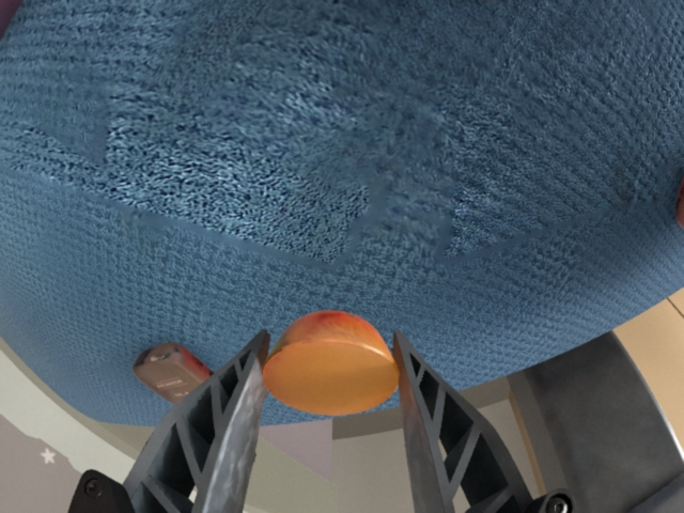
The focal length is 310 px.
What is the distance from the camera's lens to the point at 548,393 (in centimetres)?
21.9

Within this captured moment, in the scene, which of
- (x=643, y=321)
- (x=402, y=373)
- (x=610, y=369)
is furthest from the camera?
(x=643, y=321)

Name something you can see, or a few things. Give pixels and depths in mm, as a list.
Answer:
- orange half-dome [328,353]: 74 mm

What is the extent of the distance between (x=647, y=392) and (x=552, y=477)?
12.0 centimetres

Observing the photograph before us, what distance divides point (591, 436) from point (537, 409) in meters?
0.07

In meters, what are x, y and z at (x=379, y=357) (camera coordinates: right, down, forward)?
(0.010, 0.026, 0.075)

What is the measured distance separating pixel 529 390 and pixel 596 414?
7.8 cm

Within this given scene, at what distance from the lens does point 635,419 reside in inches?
5.95

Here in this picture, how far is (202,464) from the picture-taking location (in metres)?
0.05

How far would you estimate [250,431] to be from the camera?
0.07 m

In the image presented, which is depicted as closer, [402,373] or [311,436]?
[402,373]

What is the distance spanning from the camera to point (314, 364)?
0.253 feet

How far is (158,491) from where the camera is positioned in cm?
3.9

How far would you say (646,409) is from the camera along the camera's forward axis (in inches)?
5.91

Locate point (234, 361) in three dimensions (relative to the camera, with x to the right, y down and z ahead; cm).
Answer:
(-2.8, 2.8, 7.4)

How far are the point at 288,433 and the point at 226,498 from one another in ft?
3.52

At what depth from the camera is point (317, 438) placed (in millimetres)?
1139

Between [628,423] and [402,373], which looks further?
[628,423]
